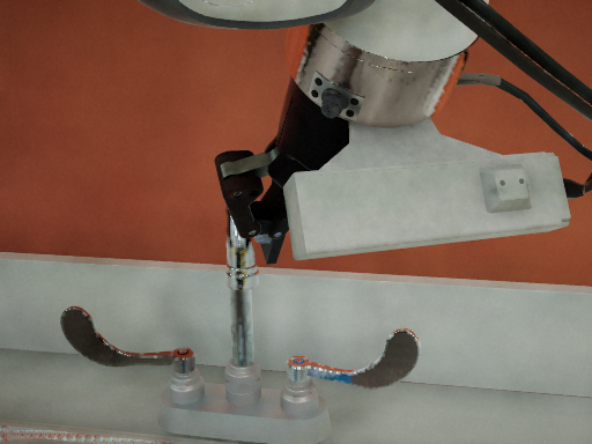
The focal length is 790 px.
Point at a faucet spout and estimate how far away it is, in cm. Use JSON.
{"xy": [241, 311], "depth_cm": 65.3}
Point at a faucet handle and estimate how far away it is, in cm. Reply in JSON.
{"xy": [396, 363], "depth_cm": 62.3}
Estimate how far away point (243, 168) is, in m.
0.448
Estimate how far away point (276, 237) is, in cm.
49.9
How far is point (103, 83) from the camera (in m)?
0.732
